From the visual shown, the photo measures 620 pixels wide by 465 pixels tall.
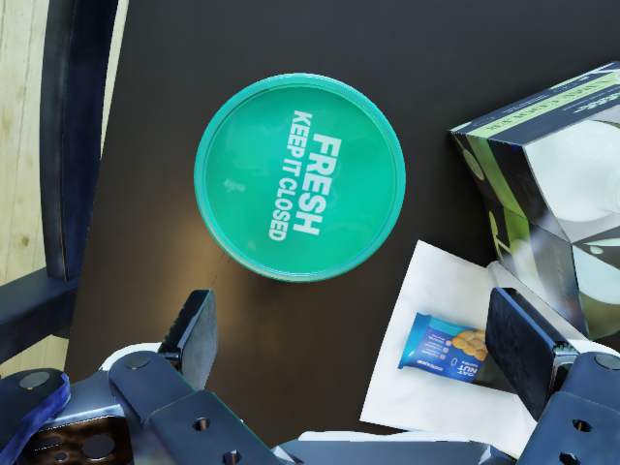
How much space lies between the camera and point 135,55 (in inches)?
11.23

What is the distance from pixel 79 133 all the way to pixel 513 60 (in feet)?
1.043

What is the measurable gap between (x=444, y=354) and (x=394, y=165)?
0.669 ft

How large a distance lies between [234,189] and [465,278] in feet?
0.647

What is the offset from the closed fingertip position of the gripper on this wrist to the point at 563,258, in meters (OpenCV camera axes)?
(0.113, -0.010, 0.066)

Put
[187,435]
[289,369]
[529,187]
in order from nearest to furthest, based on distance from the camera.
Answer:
[187,435], [529,187], [289,369]

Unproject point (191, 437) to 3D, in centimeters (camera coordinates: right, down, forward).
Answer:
(-1.8, 3.2, 6.8)

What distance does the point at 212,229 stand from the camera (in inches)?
7.34

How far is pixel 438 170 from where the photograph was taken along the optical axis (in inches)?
12.12

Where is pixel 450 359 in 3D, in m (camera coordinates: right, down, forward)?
(0.106, 0.096, 0.332)

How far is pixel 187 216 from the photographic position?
1.044 ft

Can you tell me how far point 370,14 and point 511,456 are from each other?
378 mm

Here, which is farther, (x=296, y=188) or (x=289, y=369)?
(x=289, y=369)

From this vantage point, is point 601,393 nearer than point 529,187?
Yes

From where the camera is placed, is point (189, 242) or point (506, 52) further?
point (189, 242)

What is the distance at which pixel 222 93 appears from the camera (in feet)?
0.959

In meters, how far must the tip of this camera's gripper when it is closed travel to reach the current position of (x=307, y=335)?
0.205

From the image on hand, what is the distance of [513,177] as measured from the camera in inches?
8.83

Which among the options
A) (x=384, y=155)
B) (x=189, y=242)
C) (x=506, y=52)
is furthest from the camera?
(x=189, y=242)

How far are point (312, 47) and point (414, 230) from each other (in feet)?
0.473

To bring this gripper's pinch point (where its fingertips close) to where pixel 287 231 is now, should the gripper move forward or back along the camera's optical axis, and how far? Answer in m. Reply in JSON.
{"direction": "forward", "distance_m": 0.036}

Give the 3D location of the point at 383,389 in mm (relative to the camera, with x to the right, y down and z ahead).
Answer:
(60, 129, 361)

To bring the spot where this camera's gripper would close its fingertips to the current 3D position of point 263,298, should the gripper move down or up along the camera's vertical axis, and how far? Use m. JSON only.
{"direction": "down", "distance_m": 0.028}

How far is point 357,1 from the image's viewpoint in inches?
10.84

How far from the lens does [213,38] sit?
0.925 ft

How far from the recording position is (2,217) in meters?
1.086

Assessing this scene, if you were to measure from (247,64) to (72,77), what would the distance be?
5.29 inches
